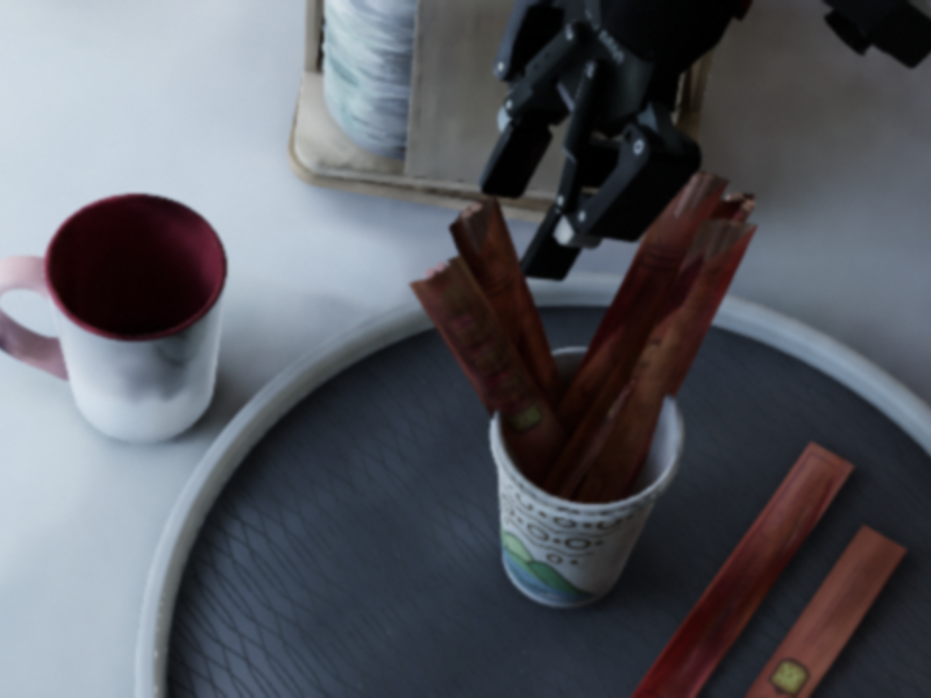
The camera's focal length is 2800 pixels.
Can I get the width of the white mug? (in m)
Approximately 0.11 m.
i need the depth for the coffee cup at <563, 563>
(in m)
Approximately 1.32 m.
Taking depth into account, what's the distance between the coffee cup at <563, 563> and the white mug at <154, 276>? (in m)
Approximately 0.27 m.
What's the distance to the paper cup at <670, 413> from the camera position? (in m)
Approximately 1.29 m.
